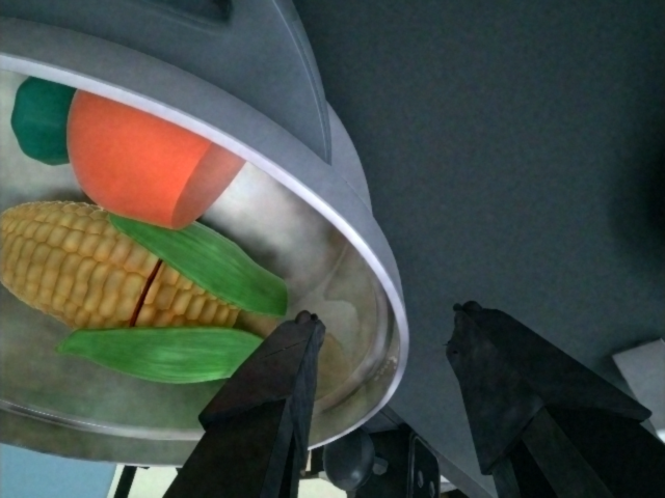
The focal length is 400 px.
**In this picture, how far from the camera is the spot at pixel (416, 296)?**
0.153 meters

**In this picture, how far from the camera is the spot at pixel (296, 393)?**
0.064 meters

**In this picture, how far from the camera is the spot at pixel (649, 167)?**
0.114 meters

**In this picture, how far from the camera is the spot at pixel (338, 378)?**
0.104 meters

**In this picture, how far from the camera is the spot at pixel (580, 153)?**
0.110 meters

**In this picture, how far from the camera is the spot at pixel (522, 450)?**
0.067 meters

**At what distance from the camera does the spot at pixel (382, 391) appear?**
0.086 meters

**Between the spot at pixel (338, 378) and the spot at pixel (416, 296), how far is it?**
0.060 meters

